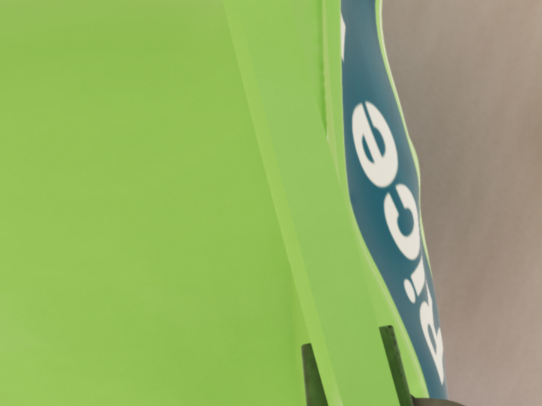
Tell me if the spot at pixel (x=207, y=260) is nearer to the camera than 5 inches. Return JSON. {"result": false}
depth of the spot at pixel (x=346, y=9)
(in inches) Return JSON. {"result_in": 8.9}
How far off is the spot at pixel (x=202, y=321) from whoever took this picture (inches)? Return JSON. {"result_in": 9.6}
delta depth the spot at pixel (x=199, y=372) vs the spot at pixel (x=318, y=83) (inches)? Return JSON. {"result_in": 3.1}
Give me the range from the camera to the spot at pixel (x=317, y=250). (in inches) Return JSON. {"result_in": 3.3}
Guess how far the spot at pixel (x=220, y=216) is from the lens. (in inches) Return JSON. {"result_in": 9.3}
